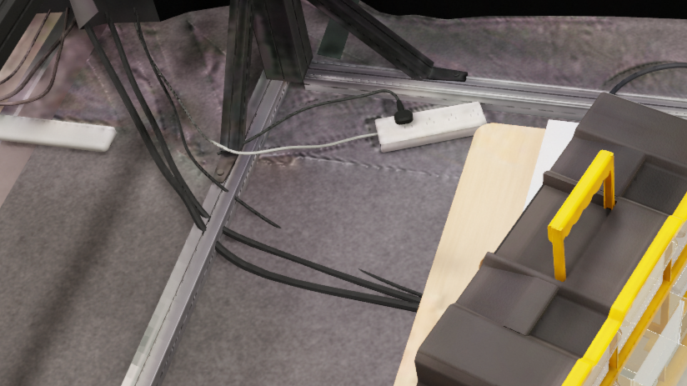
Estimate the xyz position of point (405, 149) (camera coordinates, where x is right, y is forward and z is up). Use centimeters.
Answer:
(12.5, 272.3, 8.7)

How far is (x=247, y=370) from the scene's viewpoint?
2.426 m

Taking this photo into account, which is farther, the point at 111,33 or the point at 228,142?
the point at 111,33

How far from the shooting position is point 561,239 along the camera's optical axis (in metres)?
1.242

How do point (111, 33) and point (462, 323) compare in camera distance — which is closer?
point (462, 323)

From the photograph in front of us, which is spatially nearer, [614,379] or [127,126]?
[614,379]

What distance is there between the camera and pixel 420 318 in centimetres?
169.3

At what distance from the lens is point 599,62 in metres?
2.805

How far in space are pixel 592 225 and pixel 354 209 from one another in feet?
4.316

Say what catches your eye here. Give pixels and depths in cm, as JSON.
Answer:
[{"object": "white power strip", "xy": [388, 129], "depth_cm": 272.8}]

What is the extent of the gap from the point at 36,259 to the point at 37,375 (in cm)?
28.0

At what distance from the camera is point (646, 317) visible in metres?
1.363

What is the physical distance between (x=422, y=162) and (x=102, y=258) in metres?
0.659

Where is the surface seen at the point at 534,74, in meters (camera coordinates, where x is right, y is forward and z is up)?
(0.398, 2.809, 0.247)

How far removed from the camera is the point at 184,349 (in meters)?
2.477

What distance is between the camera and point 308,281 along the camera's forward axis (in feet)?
8.329

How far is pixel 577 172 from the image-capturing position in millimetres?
1377

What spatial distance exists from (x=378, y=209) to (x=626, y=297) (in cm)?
138.5
